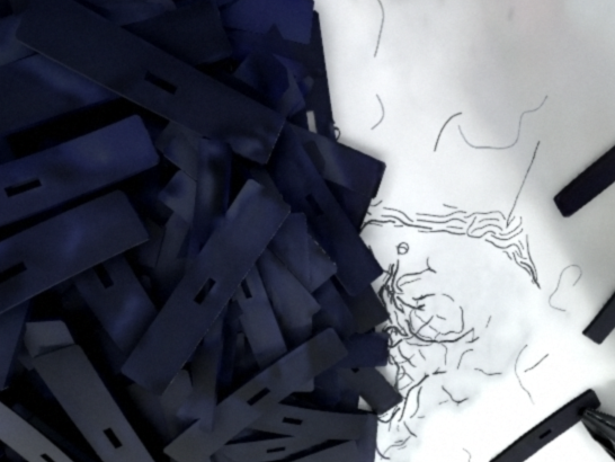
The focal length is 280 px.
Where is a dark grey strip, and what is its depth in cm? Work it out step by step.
Pixel: (144, 365)
Edge pixels: (141, 385), (271, 192)
Size in pixels = √((271 - 141)² + (385 - 192)²) = 233 px
Real size ≈ 9.6 cm
Distance = focal length · real size / size in pixels = 280 · 9.6 / 233 = 11.5 cm
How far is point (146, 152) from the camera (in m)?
0.11
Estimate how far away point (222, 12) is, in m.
0.13
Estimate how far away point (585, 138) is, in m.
0.17
